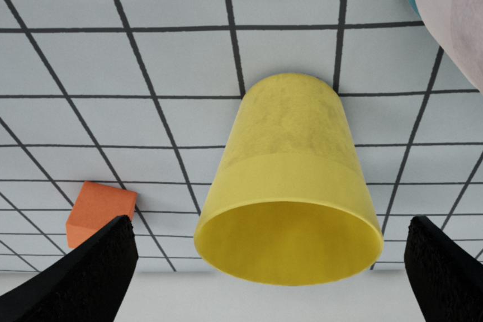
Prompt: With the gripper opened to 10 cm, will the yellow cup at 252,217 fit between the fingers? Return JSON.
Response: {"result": true}

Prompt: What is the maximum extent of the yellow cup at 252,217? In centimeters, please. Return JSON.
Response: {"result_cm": 9.6}

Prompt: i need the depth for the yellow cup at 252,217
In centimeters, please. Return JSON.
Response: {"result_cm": 19.6}

